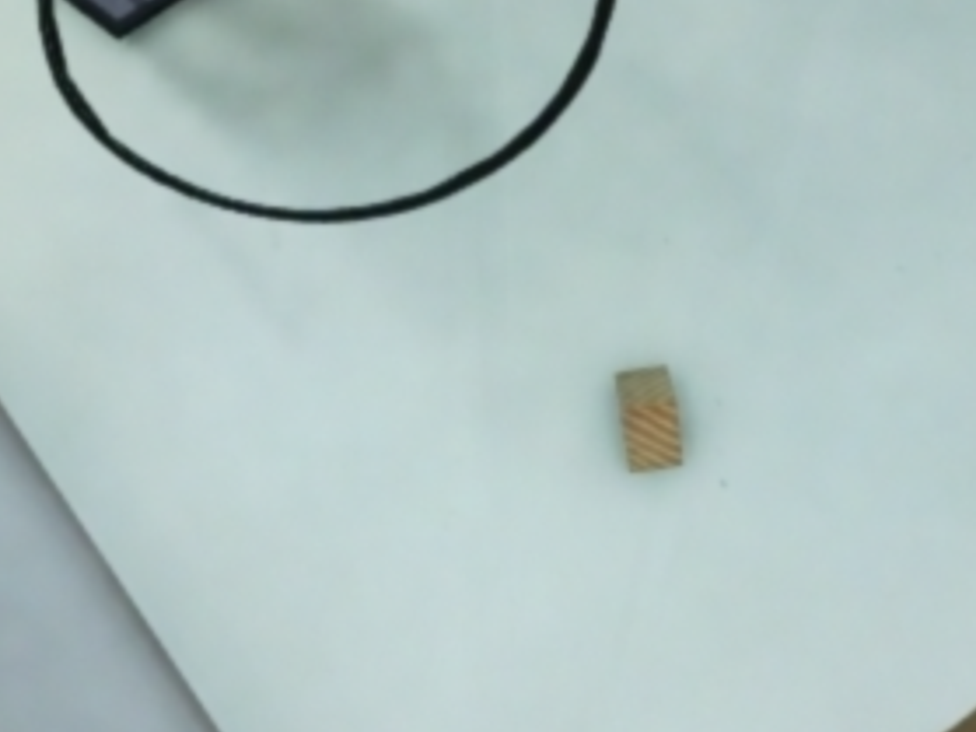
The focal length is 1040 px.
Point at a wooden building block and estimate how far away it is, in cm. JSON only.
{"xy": [655, 415], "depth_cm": 44.9}
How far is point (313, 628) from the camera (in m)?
0.469
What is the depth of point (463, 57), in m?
0.509
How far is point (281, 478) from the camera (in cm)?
48.2
